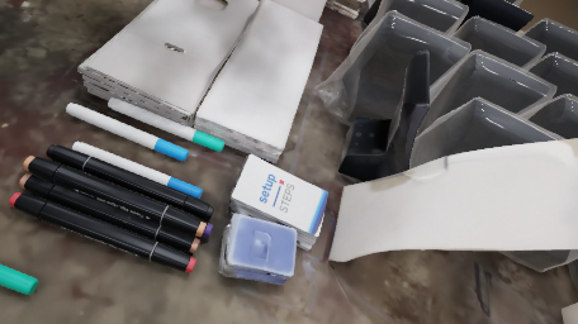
Is the black marker at (147,208) in front of the point at (57,57), as seen from the camera?
Yep
So how far is the long white strip at (429,203) from the black marker at (147,208)?
Looks like 238 mm.
Tell me if the long white strip at (429,203) is farther away than the point at (335,6).
Nope
At what distance from the camera does the point at (489,171) appear?
347 mm.
Is the point at (71,18) located more distant from the camera compared to the point at (351,251)?
Yep
